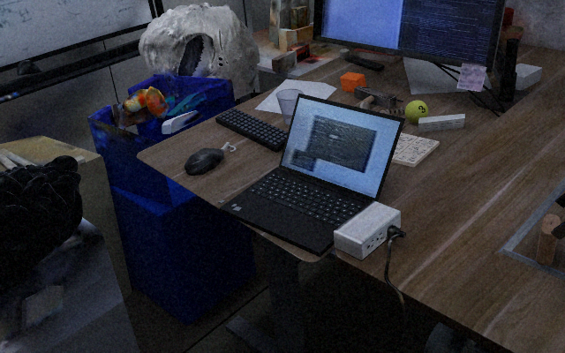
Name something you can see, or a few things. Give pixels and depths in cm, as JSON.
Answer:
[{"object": "white power strip box", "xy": [358, 246], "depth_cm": 107.8}, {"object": "dark computer mouse", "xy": [204, 155], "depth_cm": 153.6}, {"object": "black keyboard", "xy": [257, 126], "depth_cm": 169.1}, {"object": "dark laptop", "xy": [282, 204], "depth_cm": 134.4}, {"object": "remote control", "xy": [372, 67], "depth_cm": 205.7}]

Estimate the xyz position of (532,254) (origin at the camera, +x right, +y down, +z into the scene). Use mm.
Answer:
(489, 153, 1072)

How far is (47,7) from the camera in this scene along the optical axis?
2081mm

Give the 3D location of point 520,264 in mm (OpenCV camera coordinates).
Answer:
(456, 168, 1052)

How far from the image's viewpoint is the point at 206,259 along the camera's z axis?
6.937 feet

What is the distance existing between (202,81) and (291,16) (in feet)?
1.852

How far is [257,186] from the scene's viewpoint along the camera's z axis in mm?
1422

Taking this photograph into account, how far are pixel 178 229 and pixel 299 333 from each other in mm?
560

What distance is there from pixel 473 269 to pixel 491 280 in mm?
39

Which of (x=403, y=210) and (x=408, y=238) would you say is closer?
(x=408, y=238)

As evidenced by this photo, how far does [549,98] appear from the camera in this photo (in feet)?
5.386

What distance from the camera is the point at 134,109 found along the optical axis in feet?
6.710

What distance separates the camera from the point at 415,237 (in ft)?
3.756

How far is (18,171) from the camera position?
159.8 centimetres

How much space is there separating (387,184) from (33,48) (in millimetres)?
1488

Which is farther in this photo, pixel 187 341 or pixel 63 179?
pixel 187 341

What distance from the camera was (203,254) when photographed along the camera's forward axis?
6.878ft

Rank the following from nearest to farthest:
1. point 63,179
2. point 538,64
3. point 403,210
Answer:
1. point 403,210
2. point 63,179
3. point 538,64
